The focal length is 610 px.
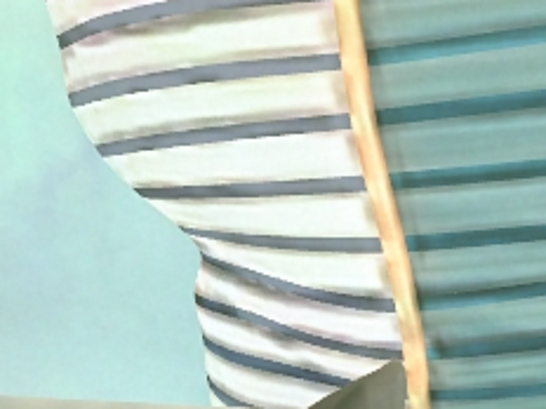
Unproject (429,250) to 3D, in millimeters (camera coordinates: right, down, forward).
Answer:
(68, 19, 253)

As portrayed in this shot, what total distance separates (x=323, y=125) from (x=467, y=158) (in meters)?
0.062

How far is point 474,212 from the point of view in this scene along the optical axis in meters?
0.237

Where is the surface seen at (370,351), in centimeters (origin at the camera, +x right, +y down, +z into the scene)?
(4.9, 6.7, 28.9)

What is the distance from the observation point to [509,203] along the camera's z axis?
0.752 ft

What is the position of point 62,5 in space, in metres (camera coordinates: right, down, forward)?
(-0.090, -0.098, 0.338)

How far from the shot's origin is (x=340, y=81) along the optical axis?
0.249 metres

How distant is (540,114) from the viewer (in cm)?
21.1

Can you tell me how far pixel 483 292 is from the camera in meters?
0.250

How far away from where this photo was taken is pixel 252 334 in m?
0.337

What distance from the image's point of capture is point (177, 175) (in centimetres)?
32.6

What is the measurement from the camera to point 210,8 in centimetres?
27.7

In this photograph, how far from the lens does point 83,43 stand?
335 mm
